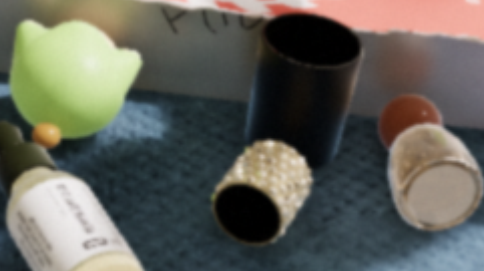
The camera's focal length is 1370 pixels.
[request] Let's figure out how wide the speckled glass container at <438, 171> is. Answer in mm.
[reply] 29 mm.
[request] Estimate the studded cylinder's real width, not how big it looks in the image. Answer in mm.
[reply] 26 mm.
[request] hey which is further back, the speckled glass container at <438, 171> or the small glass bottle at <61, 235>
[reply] The speckled glass container.
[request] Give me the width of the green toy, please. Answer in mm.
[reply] 39 mm.
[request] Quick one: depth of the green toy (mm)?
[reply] 449 mm.
